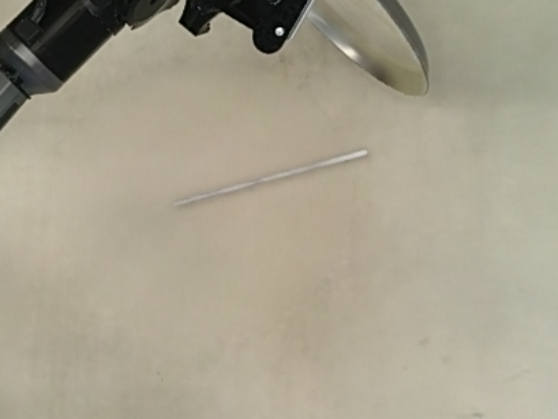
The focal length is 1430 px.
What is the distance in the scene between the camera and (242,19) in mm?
1069

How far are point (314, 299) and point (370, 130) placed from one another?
7.46 inches

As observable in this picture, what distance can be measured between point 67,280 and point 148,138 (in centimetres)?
17.1

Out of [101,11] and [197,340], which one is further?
[197,340]

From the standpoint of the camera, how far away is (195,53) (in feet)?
4.914

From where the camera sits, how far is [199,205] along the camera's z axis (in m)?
1.438

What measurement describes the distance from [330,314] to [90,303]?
0.776 ft

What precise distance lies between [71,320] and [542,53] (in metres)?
0.555

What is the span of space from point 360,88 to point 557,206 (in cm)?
23.2

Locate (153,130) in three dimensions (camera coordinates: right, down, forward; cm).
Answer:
(-13.0, -8.2, 146.7)

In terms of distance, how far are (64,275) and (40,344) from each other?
7.5 centimetres

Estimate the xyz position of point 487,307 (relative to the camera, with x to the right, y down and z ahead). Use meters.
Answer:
(0.201, 0.095, 1.397)

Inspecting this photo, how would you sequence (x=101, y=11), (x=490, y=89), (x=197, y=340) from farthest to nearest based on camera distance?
(x=490, y=89) > (x=197, y=340) > (x=101, y=11)

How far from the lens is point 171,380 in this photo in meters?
1.375

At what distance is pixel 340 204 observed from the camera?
4.713 feet

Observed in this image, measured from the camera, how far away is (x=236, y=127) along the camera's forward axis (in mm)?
1467

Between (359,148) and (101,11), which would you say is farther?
(359,148)

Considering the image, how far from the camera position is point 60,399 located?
136.9 centimetres

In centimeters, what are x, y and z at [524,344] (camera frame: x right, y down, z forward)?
(23.4, 12.9, 138.4)

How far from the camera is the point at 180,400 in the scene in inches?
53.84

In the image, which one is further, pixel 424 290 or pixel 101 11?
pixel 424 290

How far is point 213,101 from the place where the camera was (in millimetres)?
1478

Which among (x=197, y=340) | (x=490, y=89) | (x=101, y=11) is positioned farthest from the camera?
(x=490, y=89)
